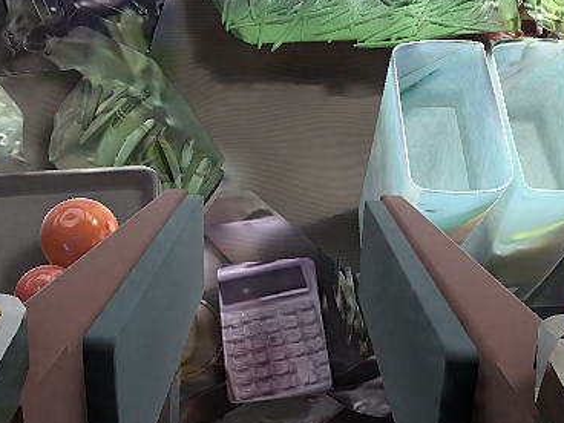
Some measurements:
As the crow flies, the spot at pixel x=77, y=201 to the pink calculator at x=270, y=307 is 12 inches.
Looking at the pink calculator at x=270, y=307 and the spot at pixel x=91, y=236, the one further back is the pink calculator at x=270, y=307.
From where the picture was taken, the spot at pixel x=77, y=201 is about 15 inches away.
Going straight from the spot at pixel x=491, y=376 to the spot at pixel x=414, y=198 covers 16 inches.
